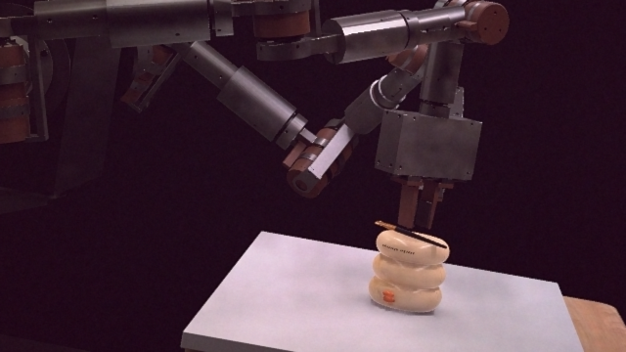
Going by depth from the camera, is the makeup brush at (388, 225) the nearer one relative to pixel (308, 72)?
Answer: Yes.
Relative to the camera, is pixel (395, 98) nearer than the cream ring shaped container at (407, 271)?
Answer: No.
Pick the farther one: pixel (475, 308) or pixel (114, 248).
Answer: Pixel (114, 248) is more distant.
